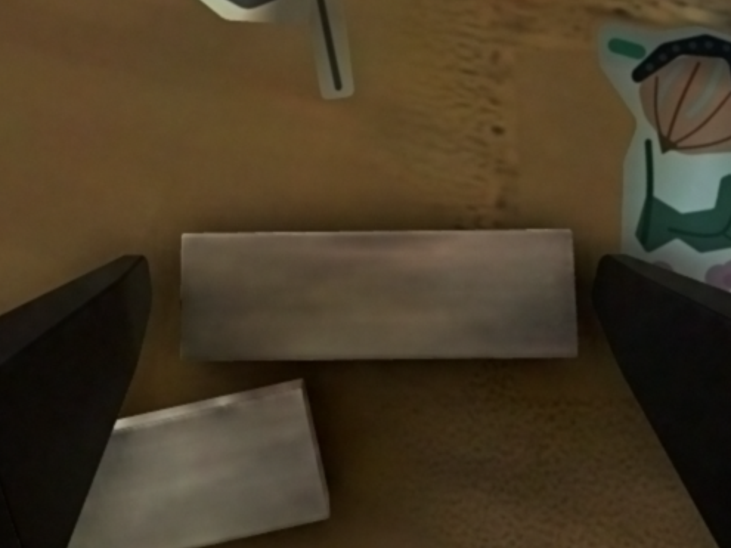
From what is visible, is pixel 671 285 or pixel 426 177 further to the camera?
pixel 426 177

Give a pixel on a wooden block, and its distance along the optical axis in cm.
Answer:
(276, 274), 11.1 cm

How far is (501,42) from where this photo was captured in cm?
13.2

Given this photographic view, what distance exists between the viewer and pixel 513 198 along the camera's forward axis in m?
0.131

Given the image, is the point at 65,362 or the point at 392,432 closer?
the point at 65,362

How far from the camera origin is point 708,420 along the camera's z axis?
9.0cm

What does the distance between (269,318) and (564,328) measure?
0.183 ft

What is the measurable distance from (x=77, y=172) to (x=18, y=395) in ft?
0.229

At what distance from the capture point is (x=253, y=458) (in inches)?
4.32

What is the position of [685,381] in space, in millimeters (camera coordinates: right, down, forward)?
(47, 16, 94)

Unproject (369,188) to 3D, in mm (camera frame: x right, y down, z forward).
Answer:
(1, -19, 128)

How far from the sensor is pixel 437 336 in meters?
0.114

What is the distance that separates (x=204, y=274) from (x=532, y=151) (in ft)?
0.248

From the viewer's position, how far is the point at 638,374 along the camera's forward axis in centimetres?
10.4

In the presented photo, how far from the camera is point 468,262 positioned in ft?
0.376

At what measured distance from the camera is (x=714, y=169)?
135 millimetres

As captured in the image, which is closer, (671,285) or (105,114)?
(671,285)
